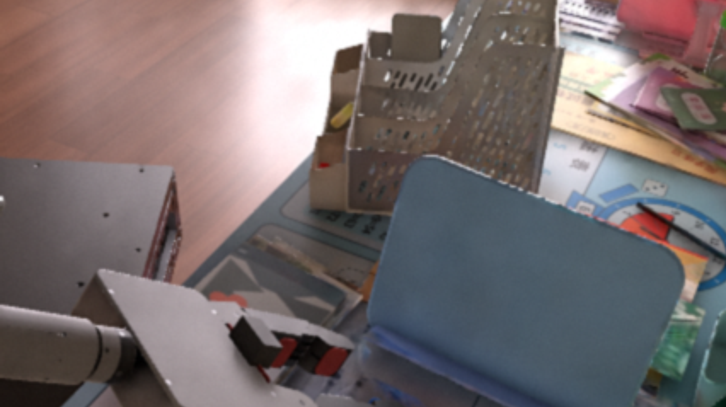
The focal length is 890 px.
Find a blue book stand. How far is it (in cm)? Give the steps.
Position in the image: (472, 268)
Endpoints: (385, 242), (653, 357)
Size in the image = √((653 − 385)² + (357 − 242)²) = 292 px
Real size ≈ 30.8 cm
Depth = focal length × real size / size in the image = 890 × 30.8 / 292 = 93.9 cm
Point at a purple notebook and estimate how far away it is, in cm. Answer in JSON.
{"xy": [634, 89], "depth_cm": 146.7}
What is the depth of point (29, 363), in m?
0.593
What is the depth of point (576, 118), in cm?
140.5
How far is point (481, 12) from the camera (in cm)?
116.1
